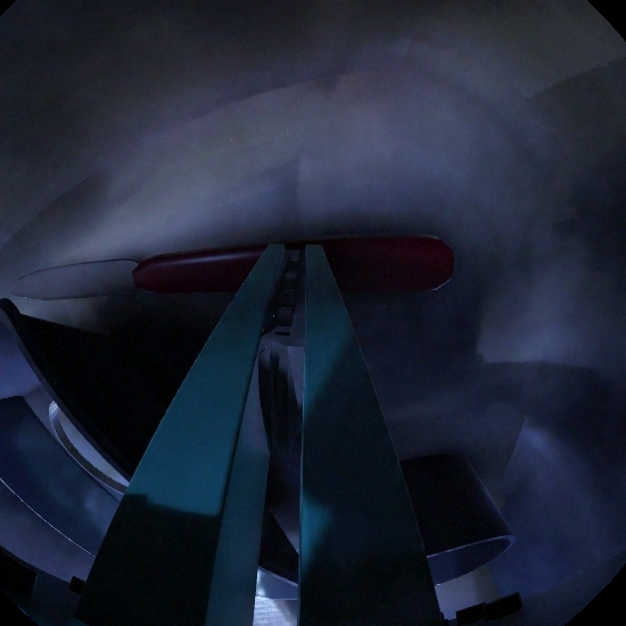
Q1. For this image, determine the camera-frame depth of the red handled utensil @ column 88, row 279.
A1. about 82 millimeters

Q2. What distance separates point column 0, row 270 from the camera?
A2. about 81 millimeters

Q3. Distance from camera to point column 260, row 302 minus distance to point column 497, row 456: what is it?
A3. about -87 millimeters

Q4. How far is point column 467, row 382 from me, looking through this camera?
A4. about 110 millimeters

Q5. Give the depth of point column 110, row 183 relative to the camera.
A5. about 71 millimeters

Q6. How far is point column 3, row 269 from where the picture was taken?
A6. about 81 millimeters

